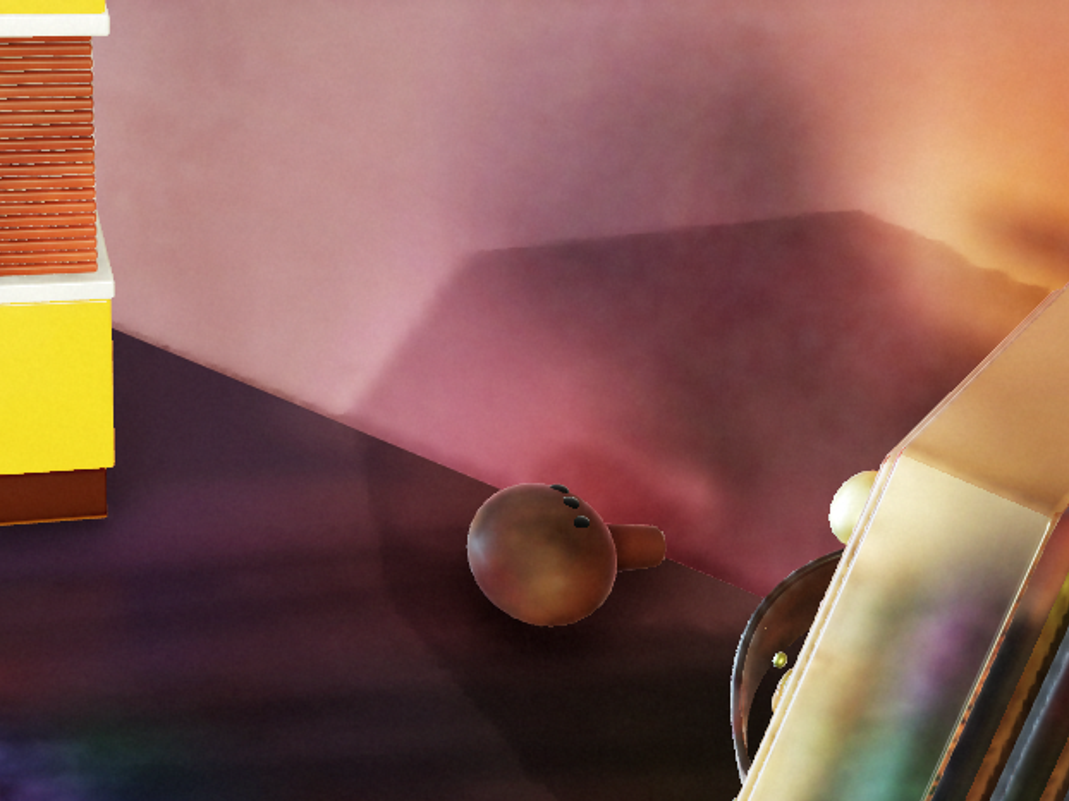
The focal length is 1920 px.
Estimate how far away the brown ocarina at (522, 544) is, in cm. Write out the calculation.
True size ≈ 4.4 cm
Opposite edges: (472, 522), (613, 584)
Apparent size = √((613 − 472)² + (584 − 522)²) = 154 px
Distance from the camera = focal length × true size / apparent size = 1920 × 4.4 / 154 = 54.9 cm
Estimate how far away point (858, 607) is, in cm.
35.0
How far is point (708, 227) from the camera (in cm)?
53.4
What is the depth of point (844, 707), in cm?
35.1
